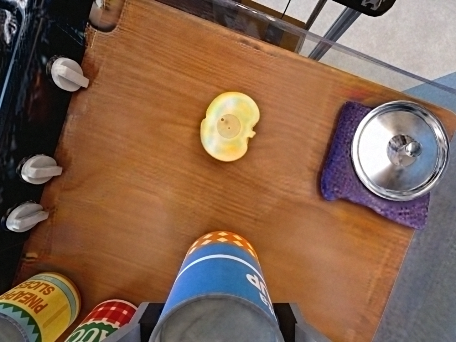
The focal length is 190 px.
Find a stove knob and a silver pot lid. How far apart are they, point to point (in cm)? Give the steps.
Stove knob: at (34, 166), depth ≈ 17.0 cm
Silver pot lid: at (388, 156), depth ≈ 18.3 cm
Difference across the image ≈ 33.1 cm
Depth difference = 18.3 - 17.0 = 1.3 cm
Distance = √(difference across the image² + depth difference²) = √(33.1² + 1.3²) = 33.1 cm
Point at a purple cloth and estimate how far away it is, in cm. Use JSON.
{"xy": [341, 187], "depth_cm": 18.7}
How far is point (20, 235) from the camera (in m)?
0.189
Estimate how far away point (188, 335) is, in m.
0.100
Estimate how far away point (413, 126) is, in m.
0.186
